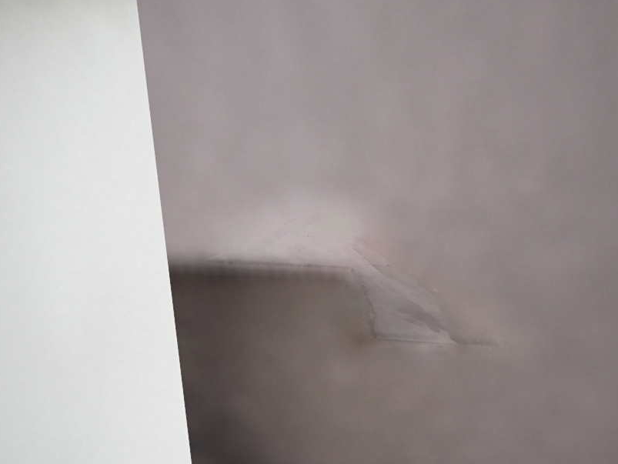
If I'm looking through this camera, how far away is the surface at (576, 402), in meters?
4.03
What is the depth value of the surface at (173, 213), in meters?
3.97
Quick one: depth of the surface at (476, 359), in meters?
4.02
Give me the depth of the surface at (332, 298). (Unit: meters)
4.01
